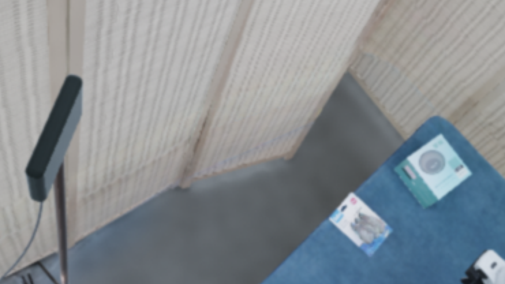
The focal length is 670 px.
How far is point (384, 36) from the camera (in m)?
2.80
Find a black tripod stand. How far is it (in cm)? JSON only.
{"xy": [38, 186], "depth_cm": 88.4}
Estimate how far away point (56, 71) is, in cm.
129.7
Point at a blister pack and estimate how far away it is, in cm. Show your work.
Pixel: (365, 230)
Endpoints: (339, 205), (382, 243)
Apparent size = √((382 - 339)² + (243 - 205)²) = 57 px
Real size ≈ 17.4 cm
Depth = focal length · real size / apparent size = 670 · 17.4 / 57 = 204.5 cm
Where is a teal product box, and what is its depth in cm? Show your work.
Pixel: (431, 165)
Endpoints: (409, 189), (455, 153)
Apparent size = √((455 - 409)² + (189 - 153)²) = 58 px
Real size ≈ 18.6 cm
Depth = focal length · real size / apparent size = 670 · 18.6 / 58 = 214.9 cm
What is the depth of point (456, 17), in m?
2.44
